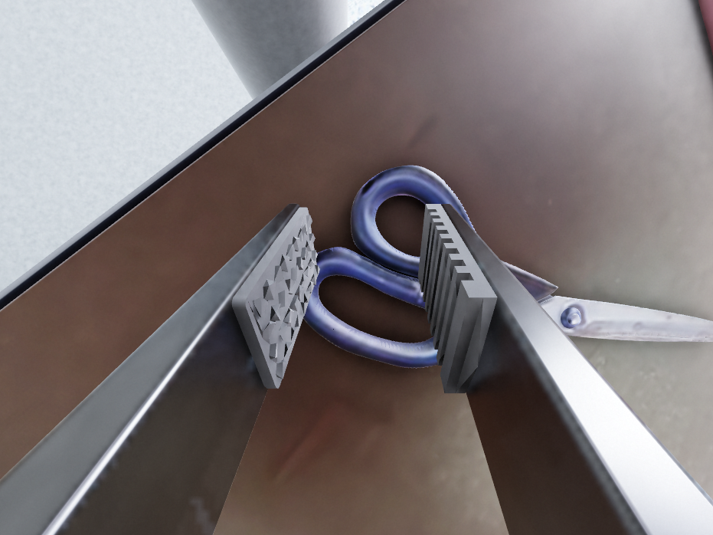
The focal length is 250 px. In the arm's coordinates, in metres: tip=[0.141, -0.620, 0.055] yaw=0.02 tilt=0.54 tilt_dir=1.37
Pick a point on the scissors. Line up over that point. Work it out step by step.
Scissors: pixel (389, 187)
Spot straight below the gripper: (364, 244)
Gap right in the image ≈ 0.010 m
Gap up in the image ≈ 0.023 m
Image right, in the arm's axes = (cos(yaw), sin(yaw)) = (cos(0.02), sin(0.02)) = (1.000, 0.020)
Image up, in the arm's axes = (-sin(yaw), cos(yaw)) = (-0.020, 1.000)
Move = gap right · image right + gap up · image up = 0.010 · (1.000, 0.020) + 0.023 · (-0.020, 1.000) = (0.010, 0.023) m
New position = tip + move = (0.141, -0.620) + (0.010, 0.023) = (0.151, -0.597) m
Length of the move = √(0.010² + 0.023²) = 0.025 m
Lined up before moving (within 0.02 m)? 0.025 ≥ 0.02, so no
